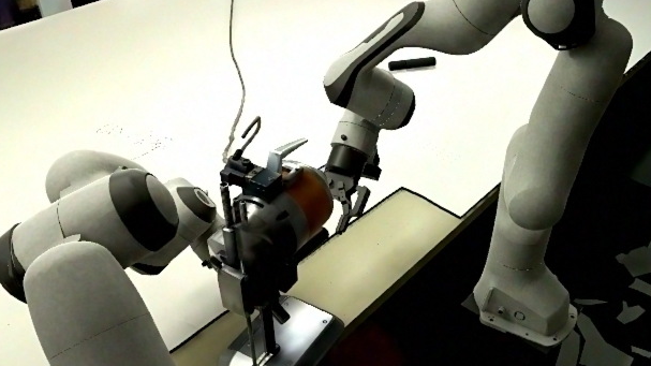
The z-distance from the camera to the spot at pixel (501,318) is 4.2 feet.
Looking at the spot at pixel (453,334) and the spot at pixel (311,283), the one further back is the spot at pixel (453,334).
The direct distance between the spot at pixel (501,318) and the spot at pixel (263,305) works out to 1.7 feet.
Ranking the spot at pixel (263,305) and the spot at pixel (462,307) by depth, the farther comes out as the spot at pixel (462,307).
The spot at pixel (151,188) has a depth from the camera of 2.5 feet.
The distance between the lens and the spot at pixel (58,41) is 7.8 feet.
